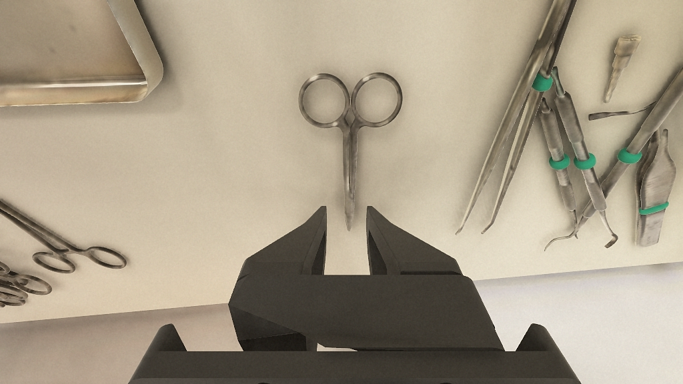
how far away is the flat steel tweezers at 660,168 from the spot at pixel 563,44
Answer in millimetres.
=> Straight line: 96 mm.
How far apart are the steel dental scaler at 549,126 and the steel dental instrument at 583,161 in real space, point to point (millimetres)?
=> Just about 30 mm.
depth from camera for the steel dental instrument at 583,161
Answer in millimetres.
=> It's about 141 mm away.
the camera and the small steel scissors at 339,122 less than 60 mm apart? Yes or no?
=> no
Is it the flat steel tweezers at 660,168 or the spot at pixel 297,359 that's closer to the camera?
=> The spot at pixel 297,359 is closest.
What is the depth value of the long steel tweezers at 534,77 (millimetres)?
=> Roughly 112 mm.
How far is the long steel tweezers at 534,77 from the small steel scissors at 339,122 (millimetres)?
=> It's about 79 mm.
